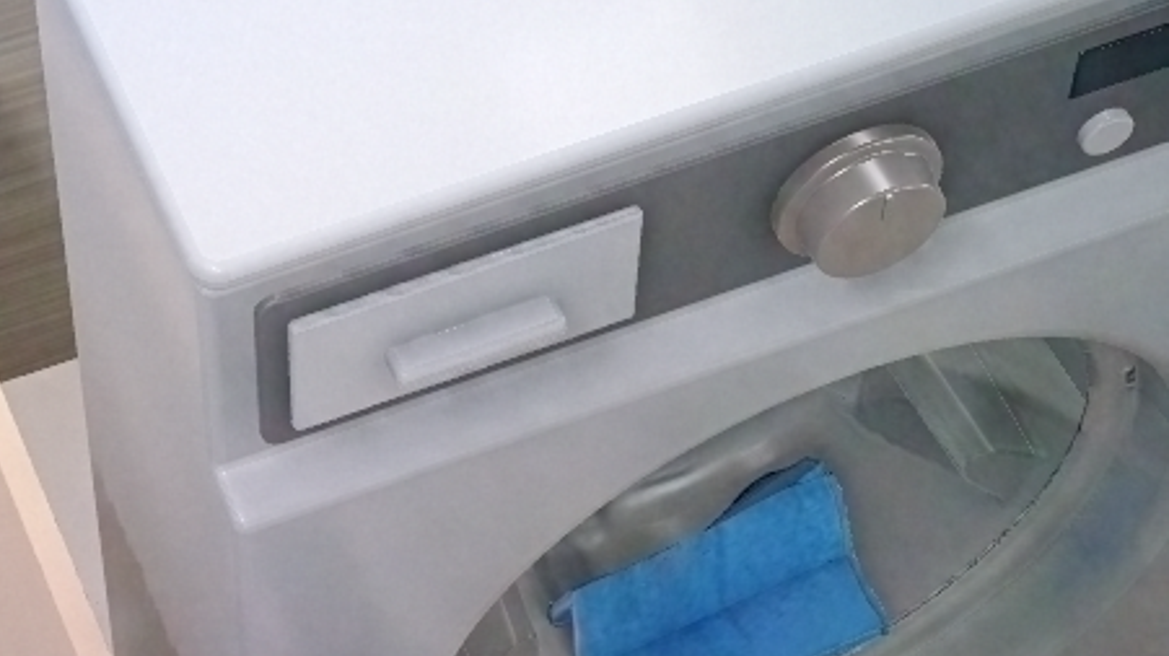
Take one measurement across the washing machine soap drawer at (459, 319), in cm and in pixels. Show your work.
Physical size: about 10.0 cm
Edges: (290, 377), (637, 259)
Size in pixels = sqrt((637 - 290)^2 + (377 - 259)^2) = 367 px
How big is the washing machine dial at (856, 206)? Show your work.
Physical size: about 4.8 cm
Edges: (788, 248), (940, 157)
Size in pixels = sqrt((940 - 788)^2 + (248 - 157)^2) = 177 px
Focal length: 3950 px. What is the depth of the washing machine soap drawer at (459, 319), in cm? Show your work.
Depth = focal length * physical size / size in pixels = 3950 * 10.0 / 367 = 107.6 cm
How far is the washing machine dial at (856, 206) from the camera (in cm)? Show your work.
Depth = focal length * physical size / size in pixels = 3950 * 4.8 / 177 = 107.1 cm
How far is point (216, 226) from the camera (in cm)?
101.7
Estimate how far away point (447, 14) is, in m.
1.052
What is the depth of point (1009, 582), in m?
1.348
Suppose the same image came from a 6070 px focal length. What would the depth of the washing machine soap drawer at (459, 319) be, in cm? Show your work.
Depth = focal length * physical size / size in pixels = 6070 * 10.0 / 367 = 165.4 cm
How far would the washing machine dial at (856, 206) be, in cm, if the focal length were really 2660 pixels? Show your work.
Depth = focal length * physical size / size in pixels = 2660 * 4.8 / 177 = 72.1 cm
